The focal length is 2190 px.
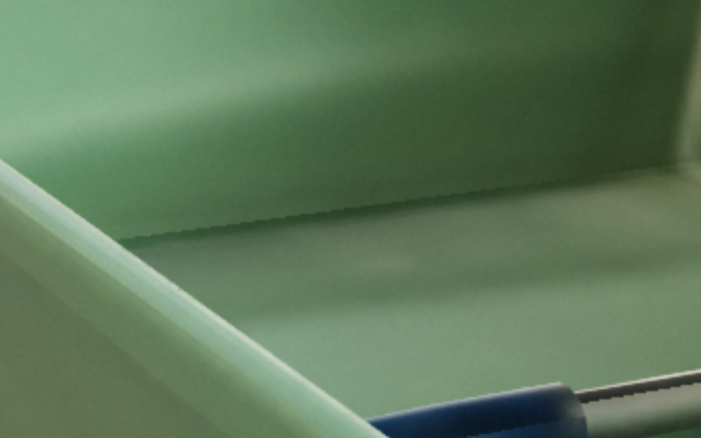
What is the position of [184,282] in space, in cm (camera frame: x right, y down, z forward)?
(-2.8, 1.1, 37.7)

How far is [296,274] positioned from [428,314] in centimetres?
3.0

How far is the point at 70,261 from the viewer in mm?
202

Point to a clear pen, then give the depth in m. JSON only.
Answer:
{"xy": [616, 416], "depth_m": 0.302}

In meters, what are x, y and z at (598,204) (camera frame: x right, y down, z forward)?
(0.048, -0.003, 0.428)

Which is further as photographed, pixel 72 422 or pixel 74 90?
pixel 74 90

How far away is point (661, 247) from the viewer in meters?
0.402

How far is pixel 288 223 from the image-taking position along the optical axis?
410 mm

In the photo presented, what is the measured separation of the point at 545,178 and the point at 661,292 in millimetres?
67

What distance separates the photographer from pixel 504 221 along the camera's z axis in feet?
1.366

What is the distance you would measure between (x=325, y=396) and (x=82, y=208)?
23.1 cm

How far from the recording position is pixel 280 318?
0.360 m

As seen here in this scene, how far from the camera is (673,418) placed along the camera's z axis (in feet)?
1.008

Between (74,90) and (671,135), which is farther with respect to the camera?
(671,135)

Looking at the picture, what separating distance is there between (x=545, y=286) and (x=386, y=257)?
3.1 centimetres

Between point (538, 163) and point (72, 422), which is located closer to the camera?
point (72, 422)

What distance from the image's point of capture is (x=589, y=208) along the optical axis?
42.5cm

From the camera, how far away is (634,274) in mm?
387
